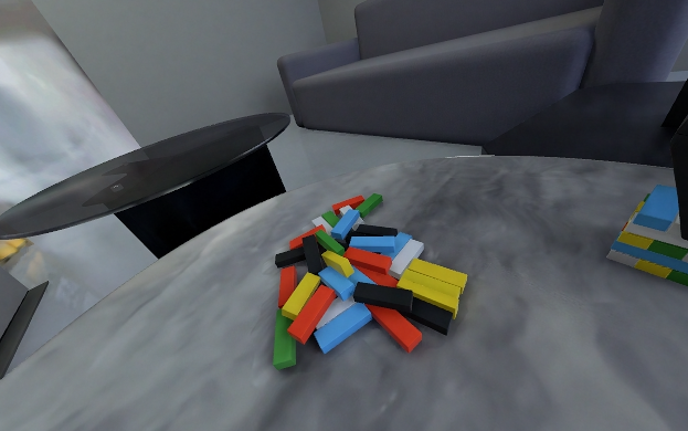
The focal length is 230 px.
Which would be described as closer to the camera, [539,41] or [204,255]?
[204,255]

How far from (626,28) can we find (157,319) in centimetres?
125.4

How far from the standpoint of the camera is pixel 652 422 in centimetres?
12.9

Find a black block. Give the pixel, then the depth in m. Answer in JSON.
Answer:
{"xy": [422, 313], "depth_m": 0.193}

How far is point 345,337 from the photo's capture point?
19.9cm

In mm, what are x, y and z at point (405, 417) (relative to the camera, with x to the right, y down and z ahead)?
(41, 132, 152)

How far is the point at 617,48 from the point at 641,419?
1027 millimetres

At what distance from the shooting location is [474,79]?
95.2cm

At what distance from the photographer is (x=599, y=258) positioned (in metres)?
0.210

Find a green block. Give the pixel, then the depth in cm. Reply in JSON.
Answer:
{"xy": [677, 279], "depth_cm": 17.9}

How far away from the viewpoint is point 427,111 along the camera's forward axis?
3.842 feet

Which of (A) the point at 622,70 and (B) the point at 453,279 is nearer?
(B) the point at 453,279

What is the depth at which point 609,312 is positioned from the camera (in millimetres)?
175

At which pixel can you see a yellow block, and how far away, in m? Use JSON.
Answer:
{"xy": [441, 273], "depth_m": 0.221}

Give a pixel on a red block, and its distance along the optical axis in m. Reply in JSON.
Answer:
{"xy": [353, 255], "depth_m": 0.249}

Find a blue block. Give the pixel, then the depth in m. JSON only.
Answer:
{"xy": [360, 316], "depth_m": 0.203}

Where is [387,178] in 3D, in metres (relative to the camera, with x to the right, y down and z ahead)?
(0.078, -0.068, 0.416)

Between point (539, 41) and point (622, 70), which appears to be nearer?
point (622, 70)

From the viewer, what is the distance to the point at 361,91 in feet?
4.640

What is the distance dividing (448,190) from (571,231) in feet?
0.464

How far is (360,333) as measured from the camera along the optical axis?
0.663 feet

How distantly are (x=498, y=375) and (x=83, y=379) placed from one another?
37.3cm
